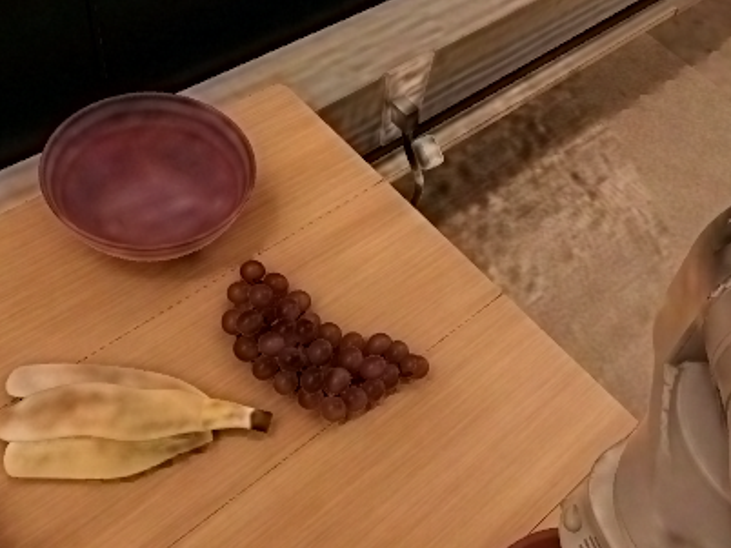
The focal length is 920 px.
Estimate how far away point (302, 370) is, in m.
0.661
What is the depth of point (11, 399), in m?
0.614
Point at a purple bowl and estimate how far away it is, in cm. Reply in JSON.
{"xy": [164, 157], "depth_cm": 75.1}
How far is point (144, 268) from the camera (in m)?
0.700
